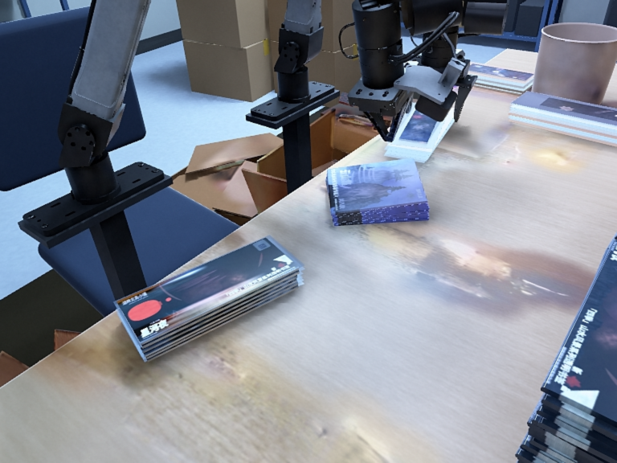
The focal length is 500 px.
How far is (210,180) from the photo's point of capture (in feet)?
5.992

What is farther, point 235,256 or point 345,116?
point 345,116

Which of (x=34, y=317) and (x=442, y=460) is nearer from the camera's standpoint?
(x=442, y=460)

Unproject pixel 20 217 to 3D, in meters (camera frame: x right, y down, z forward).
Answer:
(-1.225, -0.060, 2.113)

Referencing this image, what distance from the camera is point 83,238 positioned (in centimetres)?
119.2

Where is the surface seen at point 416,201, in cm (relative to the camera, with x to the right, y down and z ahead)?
(14.5, -4.0, 66.5)

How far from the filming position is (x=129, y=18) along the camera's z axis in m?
0.582

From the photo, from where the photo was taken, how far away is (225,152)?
1.984m

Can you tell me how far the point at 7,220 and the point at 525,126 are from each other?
205.0 centimetres

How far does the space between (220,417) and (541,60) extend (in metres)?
0.886

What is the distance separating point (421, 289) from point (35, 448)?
16.07 inches

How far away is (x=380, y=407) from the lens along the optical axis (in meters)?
0.445

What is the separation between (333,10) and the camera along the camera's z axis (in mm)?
2633

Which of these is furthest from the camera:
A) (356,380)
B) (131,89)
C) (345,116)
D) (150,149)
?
(150,149)

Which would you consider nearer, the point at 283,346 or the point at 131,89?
the point at 283,346

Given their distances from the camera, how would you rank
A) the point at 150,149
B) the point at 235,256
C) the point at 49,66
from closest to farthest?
the point at 235,256 < the point at 49,66 < the point at 150,149

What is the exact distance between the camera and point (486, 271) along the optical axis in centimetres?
59.0

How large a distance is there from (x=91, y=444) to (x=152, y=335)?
0.348 ft

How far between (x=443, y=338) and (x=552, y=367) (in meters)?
0.190

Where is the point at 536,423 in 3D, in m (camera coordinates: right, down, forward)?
(0.145, 0.122, 0.317)

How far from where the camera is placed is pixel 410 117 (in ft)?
2.979

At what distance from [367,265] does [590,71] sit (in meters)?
0.628

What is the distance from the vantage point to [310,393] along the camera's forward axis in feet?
1.510
